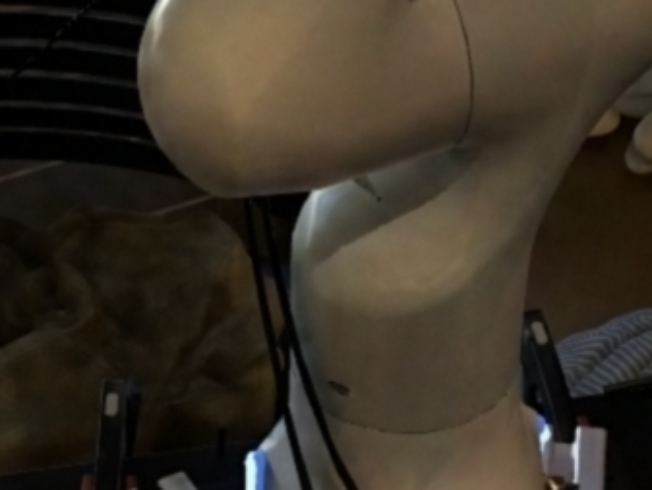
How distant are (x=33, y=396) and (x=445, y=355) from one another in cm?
71.5

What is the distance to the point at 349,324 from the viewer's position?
5.368 ft

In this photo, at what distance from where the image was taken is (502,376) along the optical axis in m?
1.68

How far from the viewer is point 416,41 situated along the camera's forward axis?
152.6 cm

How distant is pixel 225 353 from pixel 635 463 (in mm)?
465

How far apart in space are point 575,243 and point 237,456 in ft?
2.18

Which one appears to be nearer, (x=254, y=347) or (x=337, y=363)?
(x=337, y=363)

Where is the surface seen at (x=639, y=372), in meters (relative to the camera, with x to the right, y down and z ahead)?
(0.208, 0.085, 2.363)

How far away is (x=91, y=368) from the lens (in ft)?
7.68

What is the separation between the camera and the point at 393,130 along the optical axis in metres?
1.54

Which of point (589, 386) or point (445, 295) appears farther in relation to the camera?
point (589, 386)

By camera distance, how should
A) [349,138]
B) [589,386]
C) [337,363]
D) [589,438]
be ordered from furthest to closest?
[589,386] > [589,438] > [337,363] > [349,138]

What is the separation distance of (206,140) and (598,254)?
107.6cm

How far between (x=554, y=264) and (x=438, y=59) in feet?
3.42

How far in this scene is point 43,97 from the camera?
241.0 cm

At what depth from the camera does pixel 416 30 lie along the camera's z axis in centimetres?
152.5

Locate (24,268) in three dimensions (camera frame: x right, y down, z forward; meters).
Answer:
(-0.207, 0.016, 2.437)

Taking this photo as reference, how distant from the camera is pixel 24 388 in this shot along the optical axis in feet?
7.58

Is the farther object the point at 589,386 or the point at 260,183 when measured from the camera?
the point at 589,386

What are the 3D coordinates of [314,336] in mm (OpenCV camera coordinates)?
(-5, 42, 1660)

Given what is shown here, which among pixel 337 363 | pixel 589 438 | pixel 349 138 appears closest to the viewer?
pixel 349 138

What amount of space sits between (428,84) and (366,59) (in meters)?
0.04

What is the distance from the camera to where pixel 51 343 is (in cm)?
233.3
